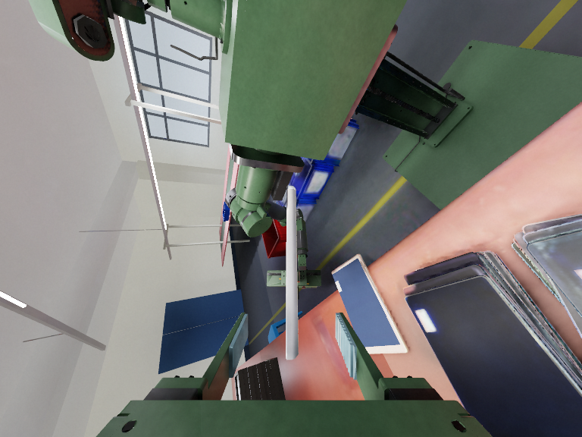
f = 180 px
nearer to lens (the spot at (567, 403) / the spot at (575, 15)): the spot at (567, 403)
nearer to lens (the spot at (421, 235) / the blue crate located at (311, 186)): the spot at (421, 235)
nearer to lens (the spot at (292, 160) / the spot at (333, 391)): the spot at (292, 160)
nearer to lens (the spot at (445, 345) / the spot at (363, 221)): the spot at (445, 345)
